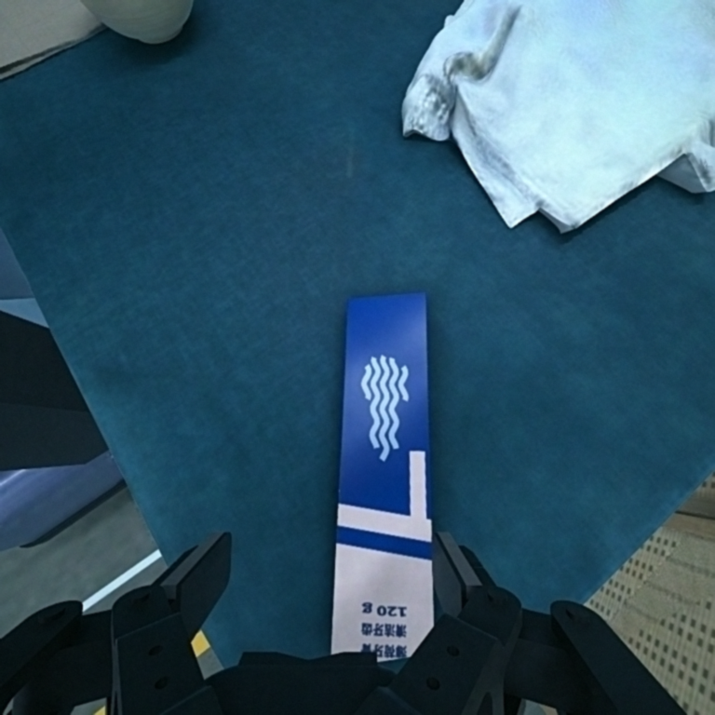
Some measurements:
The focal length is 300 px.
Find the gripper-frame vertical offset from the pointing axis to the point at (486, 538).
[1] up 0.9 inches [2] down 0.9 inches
[2] down 0.9 inches

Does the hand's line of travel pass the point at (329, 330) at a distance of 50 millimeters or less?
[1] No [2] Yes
[1] No

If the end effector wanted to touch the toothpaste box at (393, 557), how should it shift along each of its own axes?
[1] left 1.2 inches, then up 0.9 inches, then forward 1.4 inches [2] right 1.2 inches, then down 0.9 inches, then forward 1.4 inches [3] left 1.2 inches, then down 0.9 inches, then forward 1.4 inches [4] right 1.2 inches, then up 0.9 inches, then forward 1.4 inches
[2] right 1.2 inches, then down 0.9 inches, then forward 1.4 inches

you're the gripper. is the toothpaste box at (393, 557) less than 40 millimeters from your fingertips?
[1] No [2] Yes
[1] No

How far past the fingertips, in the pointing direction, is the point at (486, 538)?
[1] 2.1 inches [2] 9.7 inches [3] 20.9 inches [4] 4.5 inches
[1] 2.1 inches

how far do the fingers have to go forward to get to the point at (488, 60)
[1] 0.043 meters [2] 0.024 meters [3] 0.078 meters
[3] 0.078 meters

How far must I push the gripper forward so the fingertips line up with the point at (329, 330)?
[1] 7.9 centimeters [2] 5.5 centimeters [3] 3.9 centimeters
[1] 7.9 centimeters

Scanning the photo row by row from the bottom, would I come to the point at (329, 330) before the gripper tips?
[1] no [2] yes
[1] no

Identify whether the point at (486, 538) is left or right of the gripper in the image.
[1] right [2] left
[1] right

